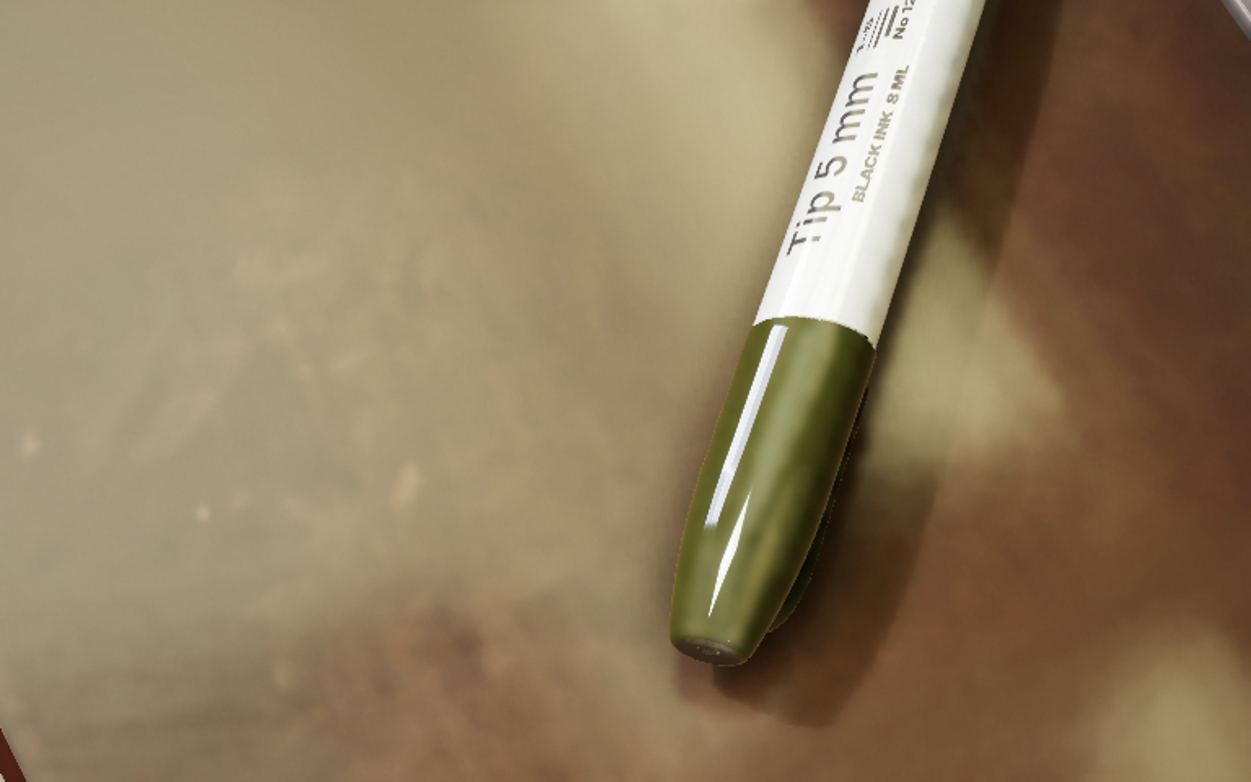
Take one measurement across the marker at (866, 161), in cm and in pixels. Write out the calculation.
Actual span ≈ 1.8 cm
Endpoints: (817, 146), (928, 181)
Span in pixels = √((928 − 817)² + (181 − 146)²) = 116 px
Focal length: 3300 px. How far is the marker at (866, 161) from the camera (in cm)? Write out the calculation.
Distance from the camera = focal length × actual span / span in pixels = 3300 × 1.8 / 116 = 51.2 cm
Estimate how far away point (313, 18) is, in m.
0.523
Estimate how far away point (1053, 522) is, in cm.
48.5
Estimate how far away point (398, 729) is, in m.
0.477
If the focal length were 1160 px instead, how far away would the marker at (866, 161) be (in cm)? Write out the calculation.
Distance from the camera = focal length × actual span / span in pixels = 1160 × 1.8 / 116 = 18.0 cm
